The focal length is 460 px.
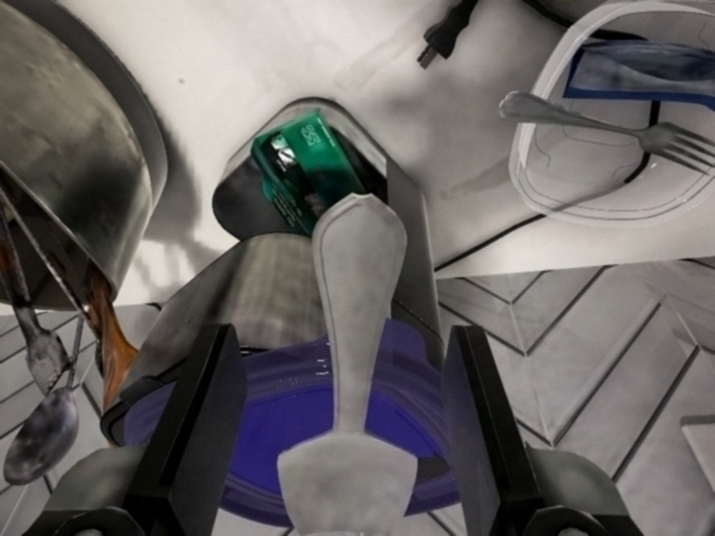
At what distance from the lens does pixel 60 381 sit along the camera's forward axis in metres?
0.481

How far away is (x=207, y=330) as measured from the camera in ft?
0.291

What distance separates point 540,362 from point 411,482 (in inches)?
8.78

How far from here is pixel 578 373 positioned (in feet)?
1.320

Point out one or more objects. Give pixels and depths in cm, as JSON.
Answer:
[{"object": "steel spoon", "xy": [51, 432], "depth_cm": 34.9}, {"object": "fork", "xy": [652, 138], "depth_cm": 35.0}, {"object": "grey serving utensil", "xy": [357, 490], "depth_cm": 25.8}, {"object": "blue packet", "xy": [632, 60], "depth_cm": 31.8}]

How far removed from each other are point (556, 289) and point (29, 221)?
0.455 m

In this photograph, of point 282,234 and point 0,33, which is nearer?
point 282,234

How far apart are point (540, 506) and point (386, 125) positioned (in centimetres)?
35.3

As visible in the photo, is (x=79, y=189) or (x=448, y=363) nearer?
(x=448, y=363)

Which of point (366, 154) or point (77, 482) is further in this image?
point (366, 154)

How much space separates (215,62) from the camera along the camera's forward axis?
1.141 ft

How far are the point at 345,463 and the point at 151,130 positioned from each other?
11.67 inches

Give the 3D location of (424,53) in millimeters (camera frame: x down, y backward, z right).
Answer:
(-158, -334, 49)

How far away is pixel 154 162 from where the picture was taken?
0.371 metres

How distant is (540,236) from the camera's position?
0.461 m

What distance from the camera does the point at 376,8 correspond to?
0.320 m

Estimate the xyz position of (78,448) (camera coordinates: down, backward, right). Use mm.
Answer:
(167, -420, -257)

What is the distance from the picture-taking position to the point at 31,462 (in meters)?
0.333
